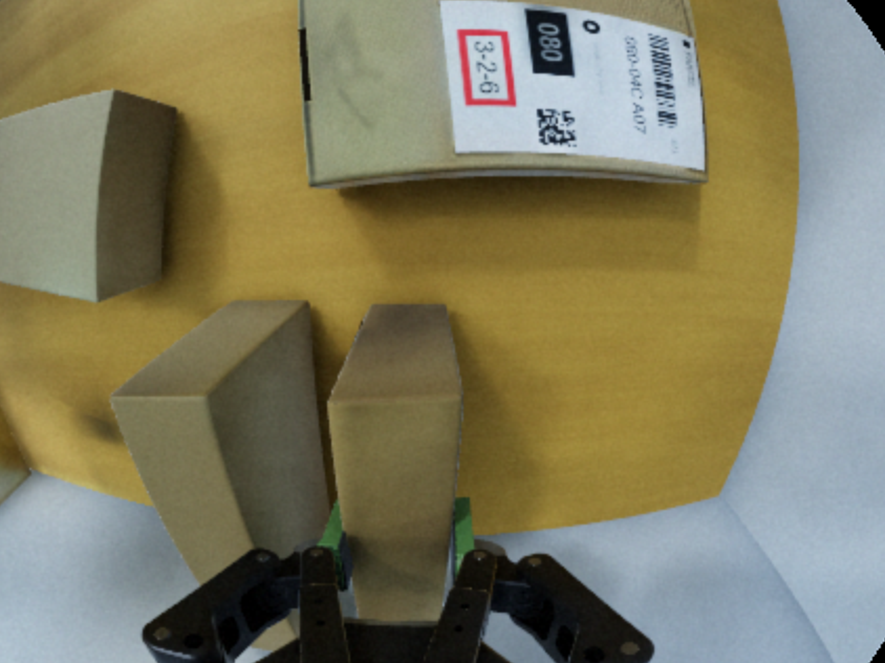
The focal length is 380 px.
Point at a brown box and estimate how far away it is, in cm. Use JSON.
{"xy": [397, 475], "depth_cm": 12.2}
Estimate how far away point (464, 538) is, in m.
0.129
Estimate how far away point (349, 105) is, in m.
0.137
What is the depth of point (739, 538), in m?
0.232
